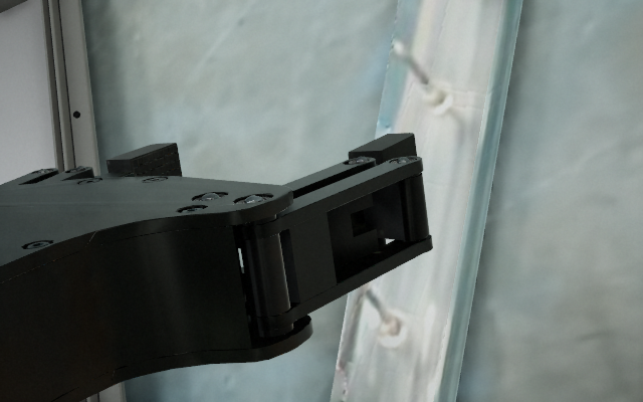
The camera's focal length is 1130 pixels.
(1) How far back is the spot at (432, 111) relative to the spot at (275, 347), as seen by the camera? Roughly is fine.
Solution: Roughly 5 inches.
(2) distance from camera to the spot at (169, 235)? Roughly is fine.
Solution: Roughly 7 inches.
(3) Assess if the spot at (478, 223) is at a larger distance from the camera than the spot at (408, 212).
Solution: Yep.
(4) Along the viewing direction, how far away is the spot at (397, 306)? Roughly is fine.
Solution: Roughly 12 inches.
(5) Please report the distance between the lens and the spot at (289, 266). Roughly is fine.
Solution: Roughly 7 inches.
